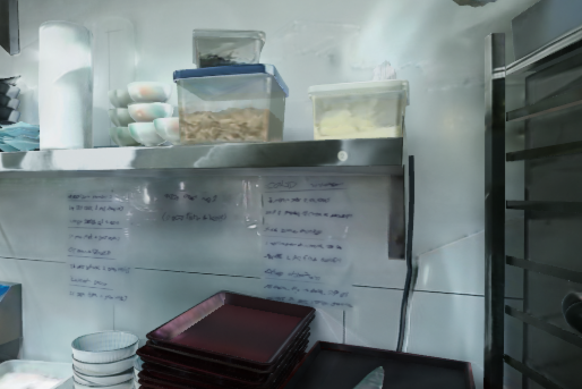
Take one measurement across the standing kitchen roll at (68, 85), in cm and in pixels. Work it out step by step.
Real span ≈ 10.1 cm
Edges: (38, 85), (93, 85)
Span in pixels = 93 − 38 = 55 px
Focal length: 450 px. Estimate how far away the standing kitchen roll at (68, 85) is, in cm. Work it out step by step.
Depth = focal length × real span / span in pixels = 450 × 10.1 / 55 = 82.6 cm
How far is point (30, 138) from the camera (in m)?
0.930
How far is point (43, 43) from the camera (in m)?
0.848
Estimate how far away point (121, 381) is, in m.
1.042
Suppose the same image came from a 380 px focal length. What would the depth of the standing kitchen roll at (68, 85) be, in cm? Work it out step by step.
Depth = focal length × real span / span in pixels = 380 × 10.1 / 55 = 69.8 cm
